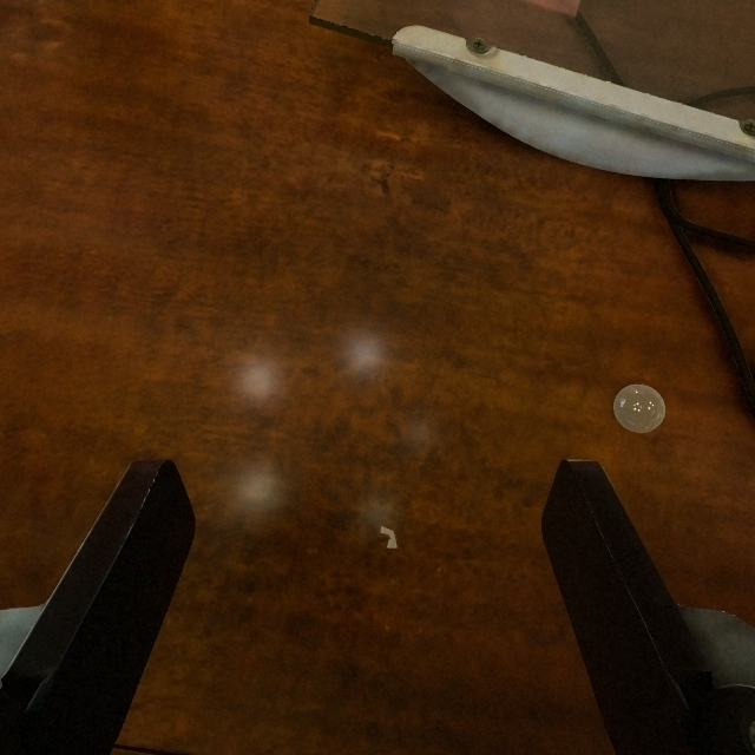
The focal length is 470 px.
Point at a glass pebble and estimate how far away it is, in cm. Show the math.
Location: (649, 413)
Edges: (639, 384), (639, 432)
Apparent span = 432 − 384 = 48 px
True span ≈ 2.1 cm
Distance = focal length × true span ÷ apparent span = 470 × 2.1 ÷ 48 = 20.6 cm
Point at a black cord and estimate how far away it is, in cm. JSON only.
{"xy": [741, 365], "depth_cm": 21.1}
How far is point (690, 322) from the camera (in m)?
0.220
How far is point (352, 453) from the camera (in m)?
0.202
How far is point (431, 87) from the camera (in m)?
0.238
